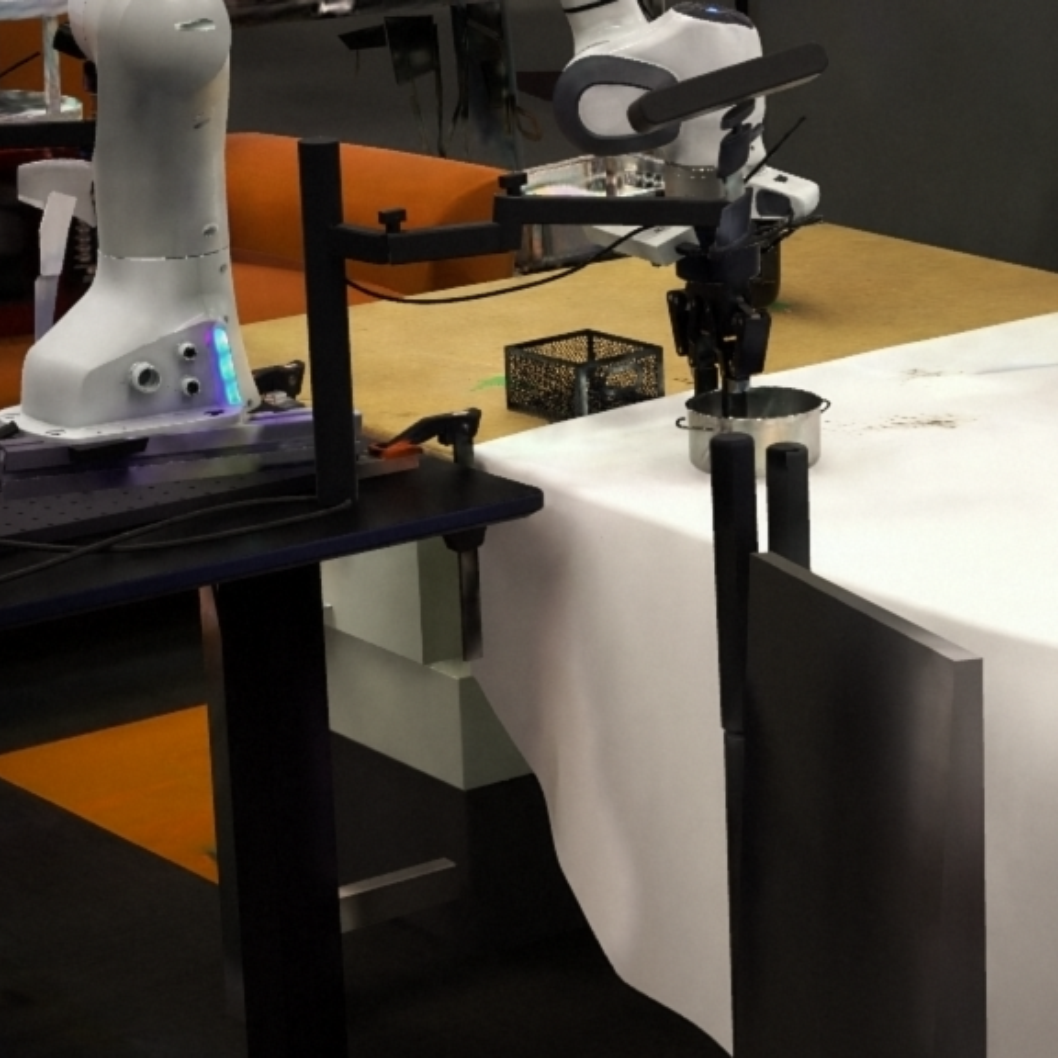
1. What would a ruler say the black mesh basket is, lengthwise?
0.5 feet or so.
2. Estimate the camera's range to the black mesh basket.
Approximately 11.8 feet.
